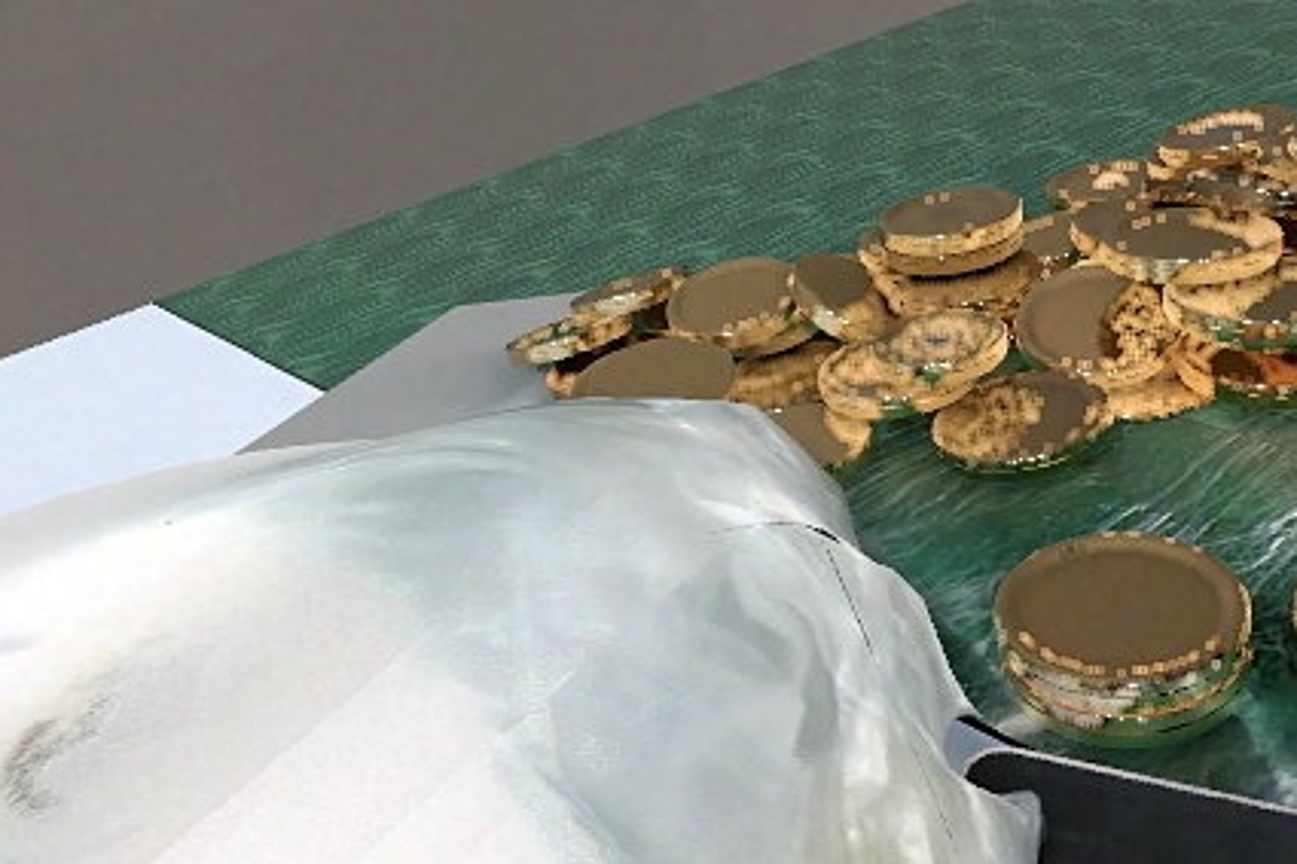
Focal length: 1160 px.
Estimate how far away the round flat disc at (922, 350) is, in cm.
49.8
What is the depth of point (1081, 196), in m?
0.679
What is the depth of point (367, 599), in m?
0.316
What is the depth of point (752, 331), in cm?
57.4
